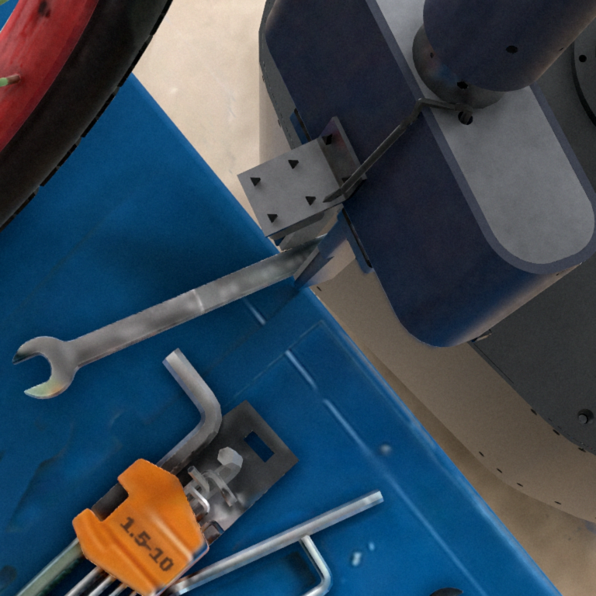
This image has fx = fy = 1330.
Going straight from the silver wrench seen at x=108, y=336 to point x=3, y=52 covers 134 mm.
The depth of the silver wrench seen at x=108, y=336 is 603 mm.
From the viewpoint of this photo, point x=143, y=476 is 608 mm away.
